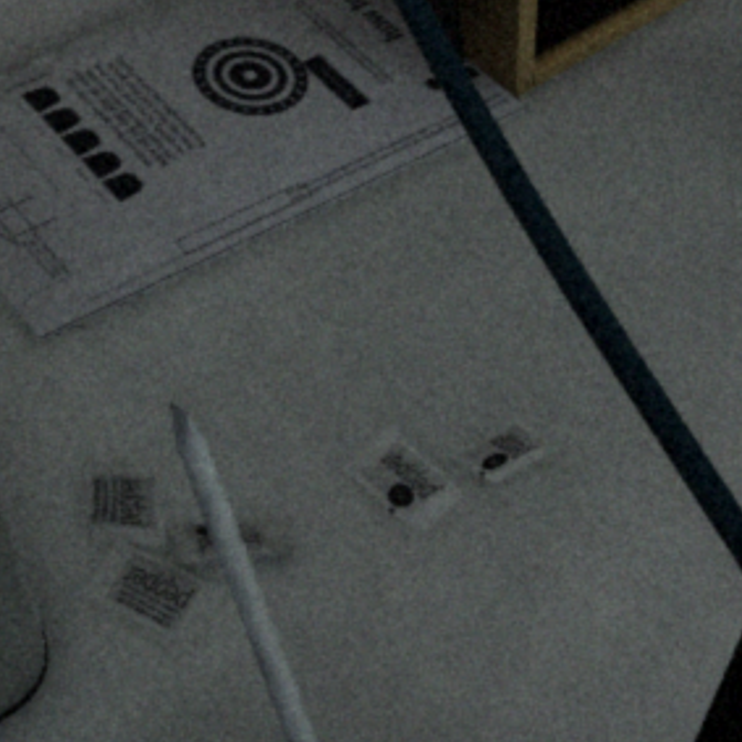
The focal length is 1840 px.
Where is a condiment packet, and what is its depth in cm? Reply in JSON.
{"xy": [129, 486], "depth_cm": 58.0}
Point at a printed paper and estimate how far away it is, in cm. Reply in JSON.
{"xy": [182, 127], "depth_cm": 69.3}
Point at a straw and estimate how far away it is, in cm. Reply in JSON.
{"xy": [253, 625], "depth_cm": 36.3}
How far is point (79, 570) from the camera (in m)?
0.56
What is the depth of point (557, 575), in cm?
56.3
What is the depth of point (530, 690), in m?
0.54
